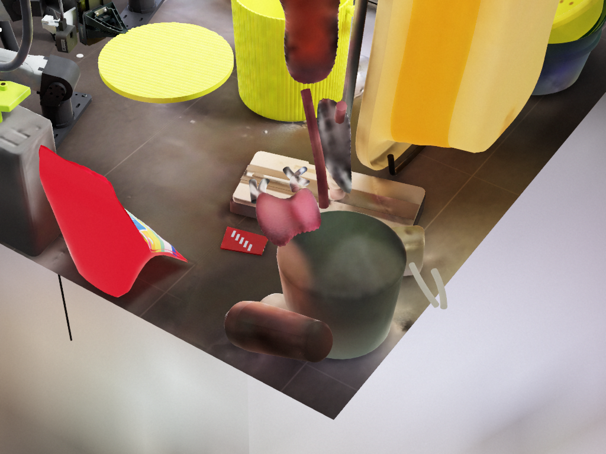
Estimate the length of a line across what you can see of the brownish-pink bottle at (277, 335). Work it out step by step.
Physical size ≈ 7.9 cm
Edge pixels: (272, 355), (284, 309)
Size in pixels = √((284 - 272)² + (355 - 309)²) = 48 px
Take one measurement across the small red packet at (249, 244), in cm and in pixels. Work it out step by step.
Physical size ≈ 8.3 cm
Edge pixels: (223, 237), (264, 248)
Size in pixels = √((264 - 223)² + (248 - 237)²) = 42 px
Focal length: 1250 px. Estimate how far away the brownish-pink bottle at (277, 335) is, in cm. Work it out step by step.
Depth = focal length × physical size / size in pixels = 1250 × 7.9 / 48 = 205.7 cm
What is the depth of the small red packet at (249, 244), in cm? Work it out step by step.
Depth = focal length × physical size / size in pixels = 1250 × 8.3 / 42 = 247.0 cm
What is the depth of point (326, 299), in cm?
205.4
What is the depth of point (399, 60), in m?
2.245
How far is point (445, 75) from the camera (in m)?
2.253
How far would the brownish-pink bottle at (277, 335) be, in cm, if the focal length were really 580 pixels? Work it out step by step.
Depth = focal length × physical size / size in pixels = 580 × 7.9 / 48 = 95.5 cm
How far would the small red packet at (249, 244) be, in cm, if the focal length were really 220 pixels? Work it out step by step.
Depth = focal length × physical size / size in pixels = 220 × 8.3 / 42 = 43.5 cm
